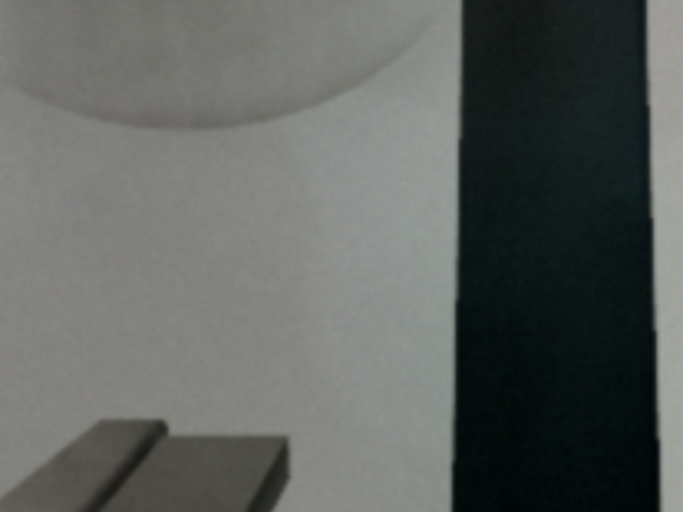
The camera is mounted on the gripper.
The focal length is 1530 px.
the surface at column 127, row 80 camera distance	24.5 centimeters.
the surface at column 242, row 8 depth estimate	22.4 centimeters.
the surface at column 146, row 474 z-depth	8.7 centimeters.
true distance the surface at column 503, row 127 to the surface at column 146, row 474	3.3 centimeters.
the surface at column 503, row 127 camera depth	10.2 centimeters.
